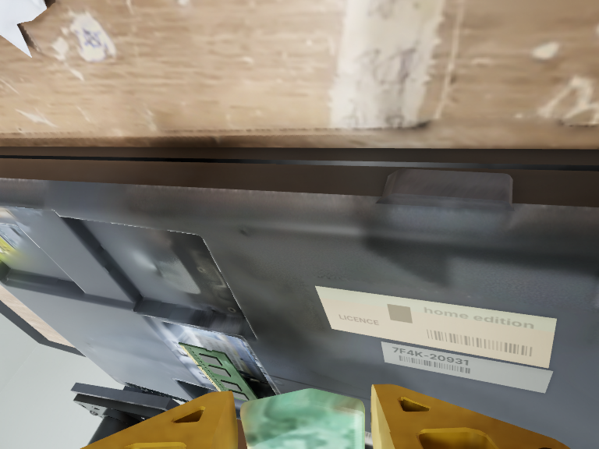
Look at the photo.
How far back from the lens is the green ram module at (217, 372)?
Around 24.6 centimeters

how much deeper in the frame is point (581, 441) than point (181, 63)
Around 3.1 centimeters

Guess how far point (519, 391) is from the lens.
Around 15.5 centimeters

